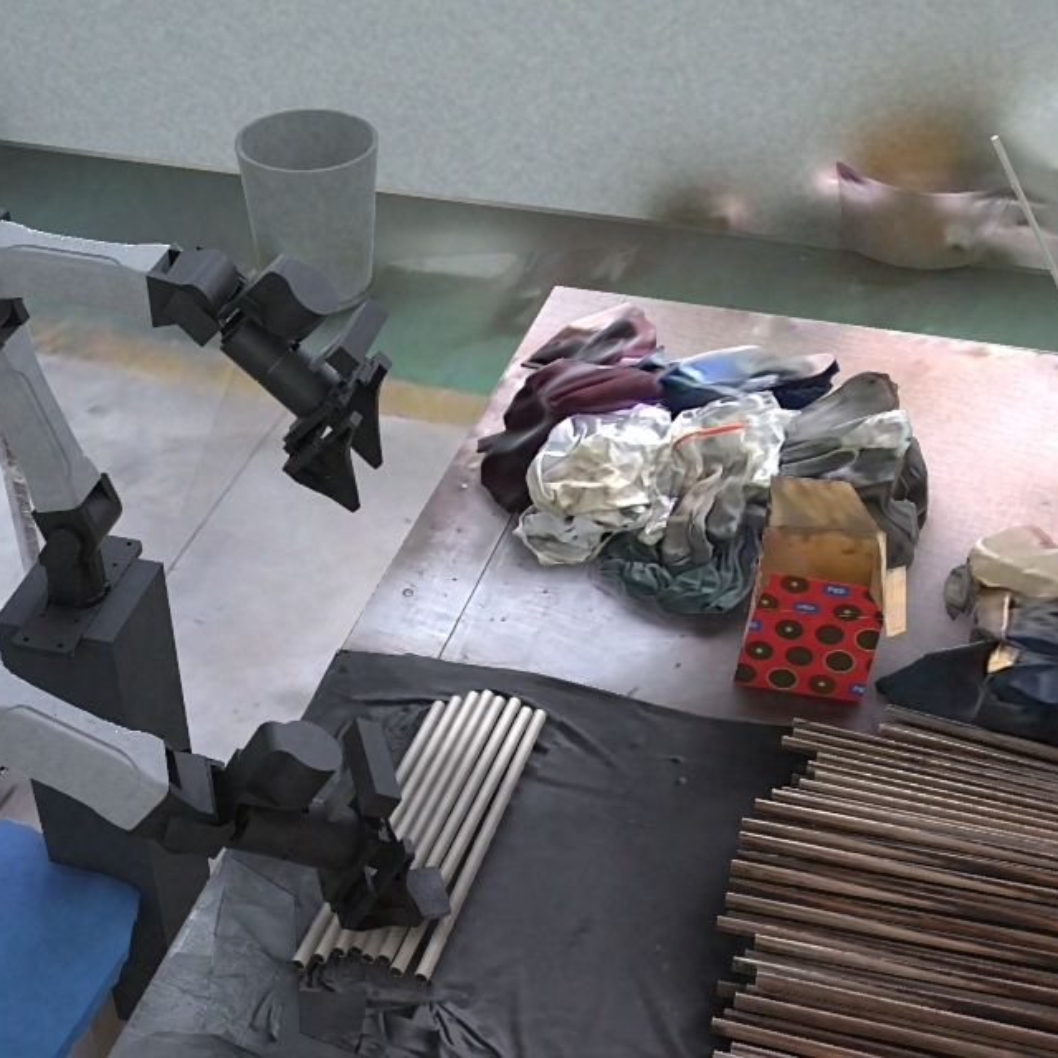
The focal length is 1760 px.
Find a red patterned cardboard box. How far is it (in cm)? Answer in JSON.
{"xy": [827, 633], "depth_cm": 179.0}
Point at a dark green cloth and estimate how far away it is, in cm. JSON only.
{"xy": [696, 579], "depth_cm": 193.5}
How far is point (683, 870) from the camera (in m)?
1.654
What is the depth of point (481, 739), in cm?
176.8
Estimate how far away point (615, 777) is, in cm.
174.6
